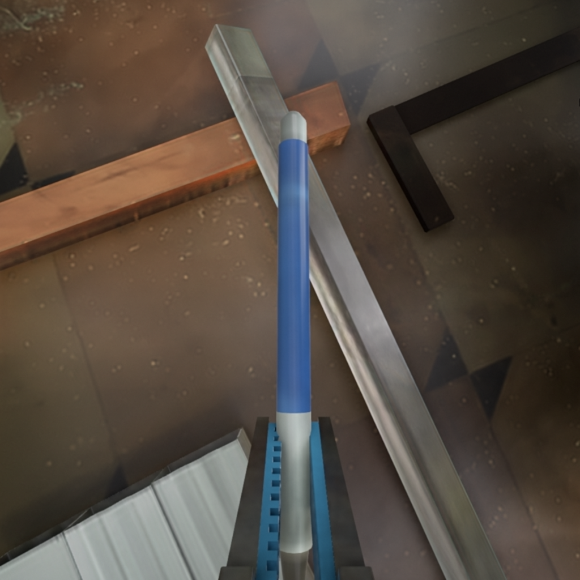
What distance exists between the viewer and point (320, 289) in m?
0.31

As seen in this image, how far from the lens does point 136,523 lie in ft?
0.91

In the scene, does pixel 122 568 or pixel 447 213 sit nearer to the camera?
pixel 122 568

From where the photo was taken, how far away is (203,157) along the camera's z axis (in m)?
0.32

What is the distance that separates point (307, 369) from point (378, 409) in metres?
0.21

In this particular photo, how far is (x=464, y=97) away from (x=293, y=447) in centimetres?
38.7

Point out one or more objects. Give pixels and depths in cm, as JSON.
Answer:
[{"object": "long silvery strip", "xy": [396, 400], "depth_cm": 29.4}, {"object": "black try square", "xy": [566, 48], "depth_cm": 38.4}, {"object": "wooden batten", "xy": [131, 196], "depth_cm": 31.7}]

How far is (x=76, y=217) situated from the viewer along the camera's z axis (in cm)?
31.3

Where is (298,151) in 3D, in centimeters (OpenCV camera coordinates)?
(0.3, -4.5, 12.4)

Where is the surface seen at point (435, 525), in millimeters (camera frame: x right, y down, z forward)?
(109, 177, 289)

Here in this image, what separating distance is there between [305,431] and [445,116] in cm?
36.0

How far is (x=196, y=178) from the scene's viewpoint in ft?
1.05

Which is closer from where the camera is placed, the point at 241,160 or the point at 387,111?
the point at 241,160

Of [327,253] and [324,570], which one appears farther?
[327,253]

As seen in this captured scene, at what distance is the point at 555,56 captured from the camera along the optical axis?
1.252ft

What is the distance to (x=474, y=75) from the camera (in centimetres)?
37.5

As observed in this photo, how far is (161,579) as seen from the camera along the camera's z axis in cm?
27.4
